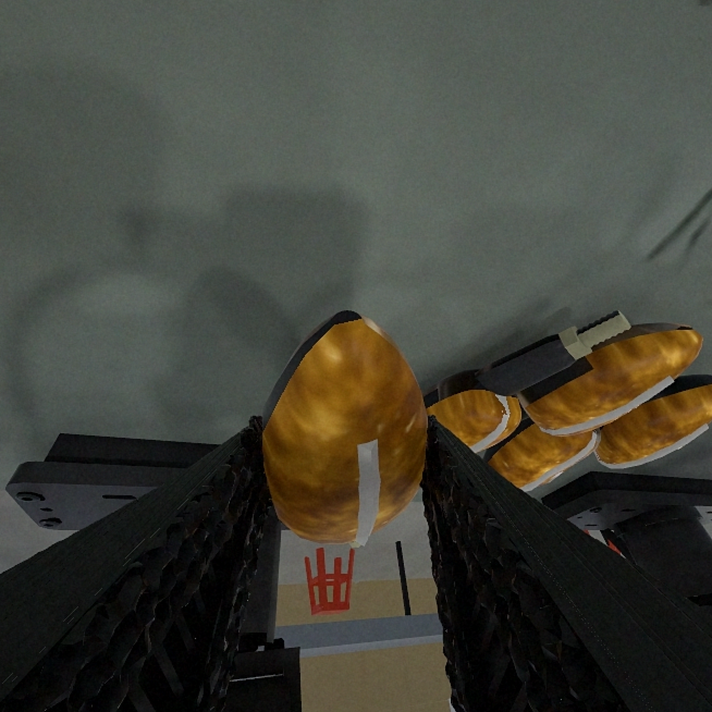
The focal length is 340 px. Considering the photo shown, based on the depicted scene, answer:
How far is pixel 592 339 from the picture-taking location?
0.122 metres

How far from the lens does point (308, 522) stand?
0.287 ft

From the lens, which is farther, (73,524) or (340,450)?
(73,524)

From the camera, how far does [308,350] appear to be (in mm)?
65

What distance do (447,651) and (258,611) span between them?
13.2cm

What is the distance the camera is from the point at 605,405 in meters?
0.135

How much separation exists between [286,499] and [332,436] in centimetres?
2.6

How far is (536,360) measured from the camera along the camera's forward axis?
0.132 meters

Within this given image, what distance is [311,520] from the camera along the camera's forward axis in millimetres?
86

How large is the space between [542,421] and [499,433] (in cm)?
2.6

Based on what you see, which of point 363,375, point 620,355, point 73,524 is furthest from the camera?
point 73,524

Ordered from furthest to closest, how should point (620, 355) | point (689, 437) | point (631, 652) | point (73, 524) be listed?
point (73, 524)
point (689, 437)
point (620, 355)
point (631, 652)

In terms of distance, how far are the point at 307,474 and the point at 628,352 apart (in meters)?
0.129

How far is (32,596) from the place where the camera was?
38mm

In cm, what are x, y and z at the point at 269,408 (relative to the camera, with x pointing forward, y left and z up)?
(7.8, 1.9, -1.2)

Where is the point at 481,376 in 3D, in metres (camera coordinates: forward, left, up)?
(0.148, -0.055, -0.009)

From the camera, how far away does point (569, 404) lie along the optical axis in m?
0.139

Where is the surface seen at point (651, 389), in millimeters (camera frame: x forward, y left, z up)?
(130, -115, -13)

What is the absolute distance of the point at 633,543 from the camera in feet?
1.004

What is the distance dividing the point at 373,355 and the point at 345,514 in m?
0.044

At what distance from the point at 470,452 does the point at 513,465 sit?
0.139 m

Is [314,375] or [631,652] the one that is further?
[314,375]

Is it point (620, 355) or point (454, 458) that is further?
point (620, 355)
